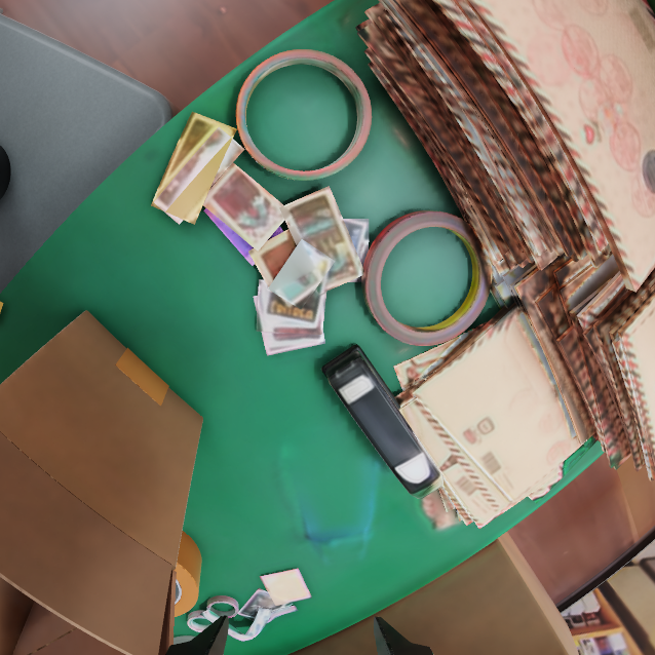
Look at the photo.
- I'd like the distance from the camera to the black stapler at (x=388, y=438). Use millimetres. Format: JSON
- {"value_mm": 314}
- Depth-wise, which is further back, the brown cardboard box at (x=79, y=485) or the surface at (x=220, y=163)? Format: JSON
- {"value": "surface at (x=220, y=163)"}
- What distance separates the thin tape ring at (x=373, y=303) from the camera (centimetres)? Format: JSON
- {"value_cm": 31.1}
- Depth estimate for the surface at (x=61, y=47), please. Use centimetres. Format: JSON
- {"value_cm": 59.6}
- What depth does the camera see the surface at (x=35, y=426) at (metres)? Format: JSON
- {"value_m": 0.180}
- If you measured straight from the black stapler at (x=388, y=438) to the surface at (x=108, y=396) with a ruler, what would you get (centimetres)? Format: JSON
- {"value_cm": 19.0}
